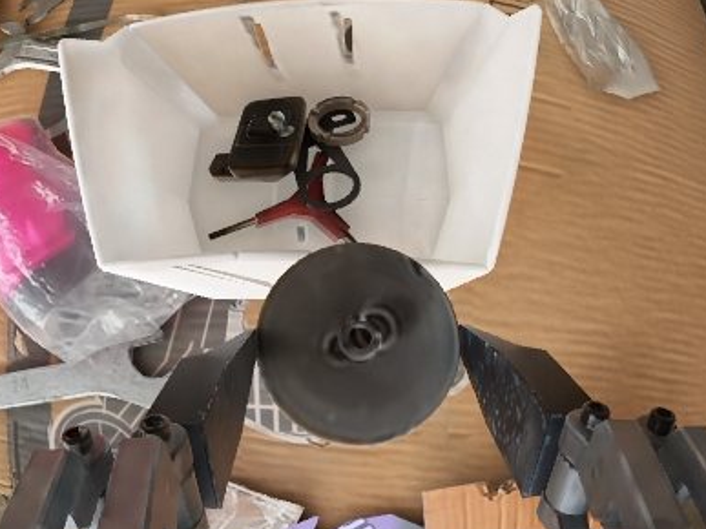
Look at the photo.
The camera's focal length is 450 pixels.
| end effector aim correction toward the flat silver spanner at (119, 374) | left 153 millimeters, then down 93 millimeters |
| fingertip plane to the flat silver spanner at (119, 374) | 133 millimeters |
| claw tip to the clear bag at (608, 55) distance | 347 millimeters |
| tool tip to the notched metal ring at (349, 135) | 160 millimeters |
